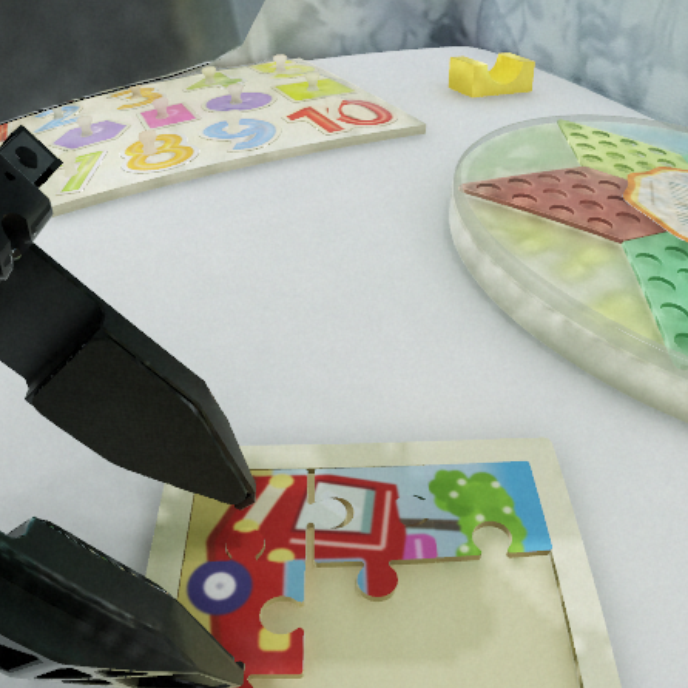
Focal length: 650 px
Give the depth of the yellow block at 500,82 relative to the camera. Use inches. Roughly 18.3in
Not the pixel distance, the real one: how far is point 375,364 from point 110,247? Use inches. Roughly 5.8in
Report the depth value at point 418,179. Use inches. Roughly 13.1in
